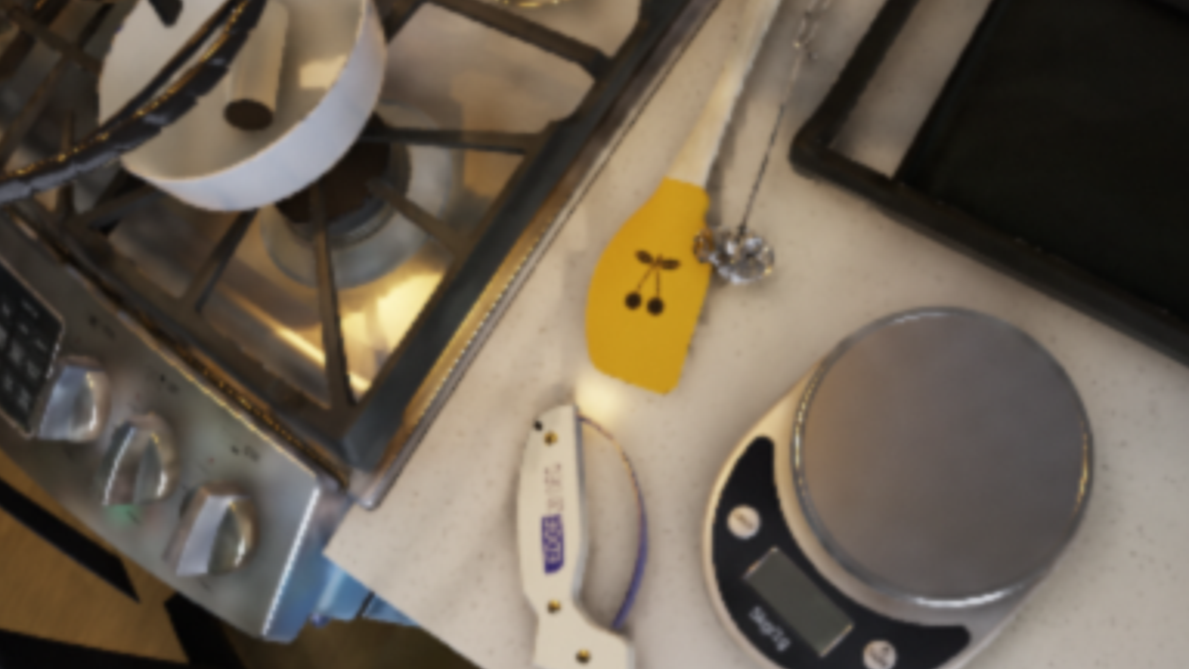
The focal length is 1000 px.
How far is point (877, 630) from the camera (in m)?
0.433
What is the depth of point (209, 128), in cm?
55.7
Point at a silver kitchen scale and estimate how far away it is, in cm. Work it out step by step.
Position in the image: (952, 441)
Edges: (746, 656), (1049, 353)
Size in the image = √((1049 − 746)² + (656 − 353)²) = 429 px
Actual size ≈ 20.2 cm
Depth = focal length × actual size ÷ size in the image = 1000 × 20.2 ÷ 429 = 47.1 cm
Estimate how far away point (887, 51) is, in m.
0.564
